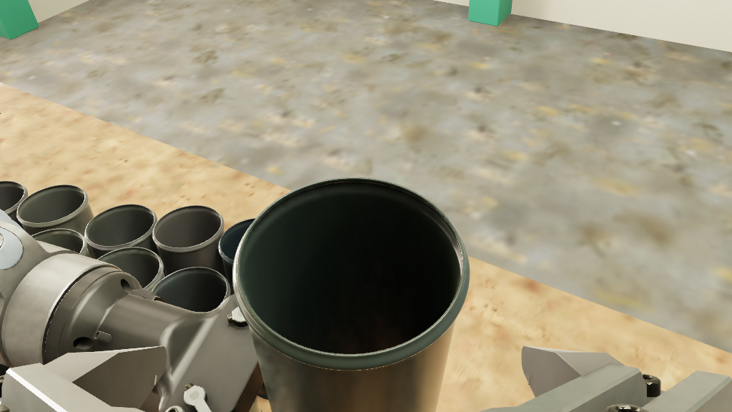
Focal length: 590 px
<question>The cylinder at 343,285 is less than 0.39m from camera, true?
Options: Yes | No</question>
<answer>Yes</answer>
<question>Is it pixel 633,400 or pixel 307,325 that's closer to the camera?
Options: pixel 307,325 | pixel 633,400</question>
<answer>pixel 633,400</answer>
<question>How much distance separates the camera from pixel 356,262?
Options: 0.29m | 0.14m | 0.07m</question>
<answer>0.29m</answer>
<question>What is the depth value of pixel 164,379?
Options: 0.69m | 3.31m | 0.32m | 1.51m</question>
<answer>0.32m</answer>
<question>Is pixel 109,293 at less than 0.16m from the camera?
Options: Yes | No</question>
<answer>No</answer>
<question>Checking: how far is pixel 408,335 from my camera right now?
Options: 0.32m | 0.68m</question>
<answer>0.32m</answer>
<question>If I drew a straight line from pixel 252,395 to the cylinder at 343,285, how long would it be?
Options: 0.17m | 0.67m | 0.08m | 0.33m</question>
<answer>0.08m</answer>
